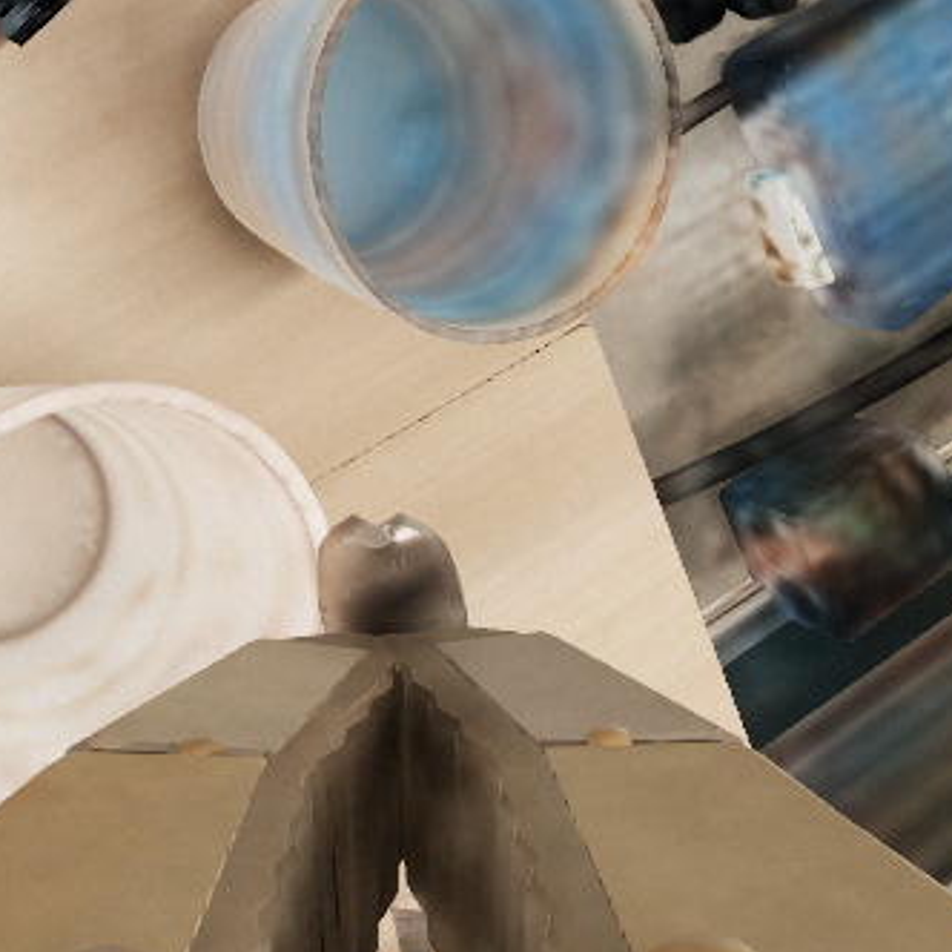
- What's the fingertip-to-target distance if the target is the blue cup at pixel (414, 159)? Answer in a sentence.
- I'd put it at 28.6 cm.
